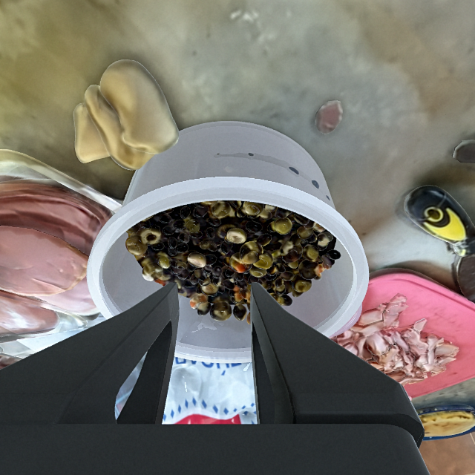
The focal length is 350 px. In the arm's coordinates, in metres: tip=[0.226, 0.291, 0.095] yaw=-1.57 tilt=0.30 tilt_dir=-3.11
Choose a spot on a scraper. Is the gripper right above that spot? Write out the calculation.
Scraper: at (456, 222)
Spot straight below the gripper: (223, 102)
Error right in the image ~ 0.201 m
Error up in the image ~ -0.095 m
Image right, in the arm's axes = (cos(yaw), sin(yaw)) = (cos(-1.57), sin(-1.57)) = (0.001, -1.000)
Image up, in the arm's axes = (-sin(yaw), cos(yaw)) = (1.000, 0.001)
Move = error right * image right + error up * image up = 0.201 * (0.001, -1.000) + (-0.095) * (1.000, 0.001) = (-0.095, -0.201) m
Goal = tip + move = (0.226, 0.291) + (-0.095, -0.201) = (0.131, 0.090) m
Distance to move = sqrt((-0.095)**2 + (-0.201)**2) = 0.222 m
Lined up (within 0.02 m)? 0.222 >= 0.02, so no
